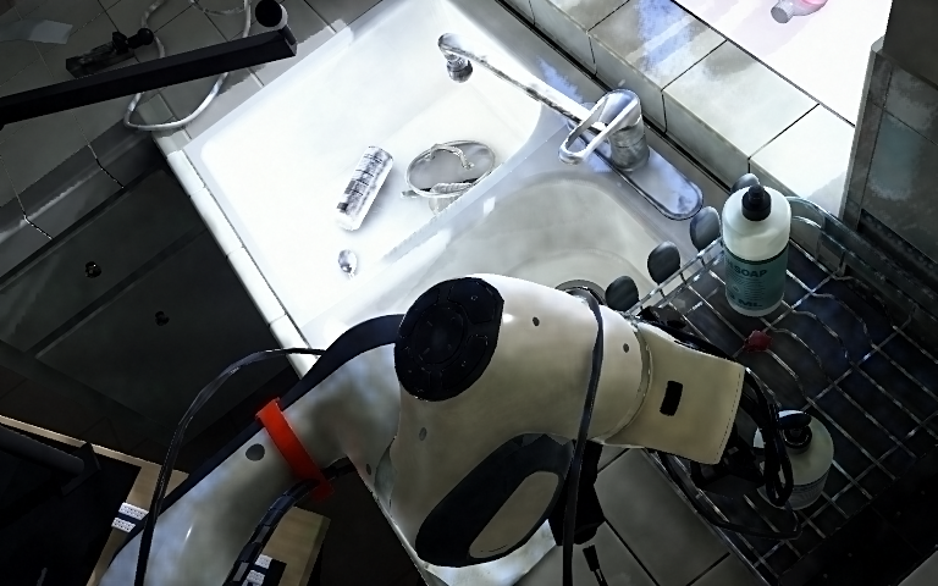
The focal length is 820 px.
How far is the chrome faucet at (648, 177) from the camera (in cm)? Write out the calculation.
Real span ≈ 5.8 cm
Endpoints: (636, 191), (664, 160)
Apparent span = √((664 - 636)² + (191 - 160)²) = 42 px
Depth = focal length × real span / apparent span = 820 × 5.8 / 42 = 113.2 cm
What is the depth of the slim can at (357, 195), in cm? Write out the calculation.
Real span ≈ 16.4 cm
Endpoints: (340, 227), (383, 149)
Apparent span = √((383 - 340)² + (227 - 149)²) = 89 px
Depth = focal length × real span / apparent span = 820 × 16.4 / 89 = 151.1 cm
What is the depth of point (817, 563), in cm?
75.2
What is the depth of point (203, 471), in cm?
51.8
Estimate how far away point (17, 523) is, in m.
1.30
